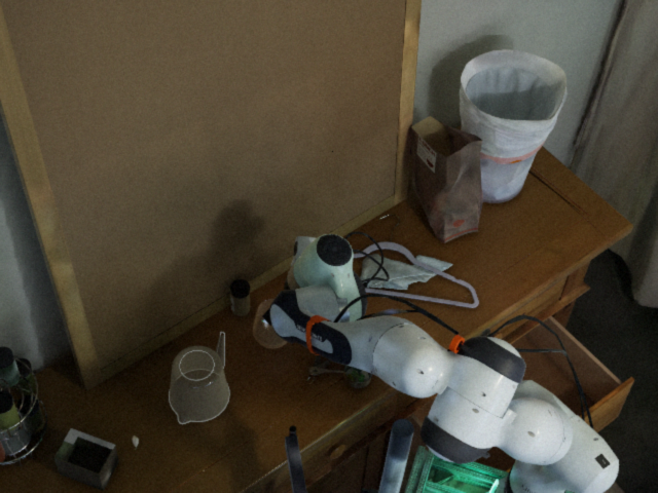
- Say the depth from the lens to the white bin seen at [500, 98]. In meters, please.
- 2.83 meters
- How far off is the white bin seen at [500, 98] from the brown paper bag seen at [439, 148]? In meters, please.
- 0.20 meters
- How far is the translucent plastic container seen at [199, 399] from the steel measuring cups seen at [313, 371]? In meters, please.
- 0.26 meters
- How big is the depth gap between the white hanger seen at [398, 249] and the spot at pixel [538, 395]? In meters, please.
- 0.62 meters
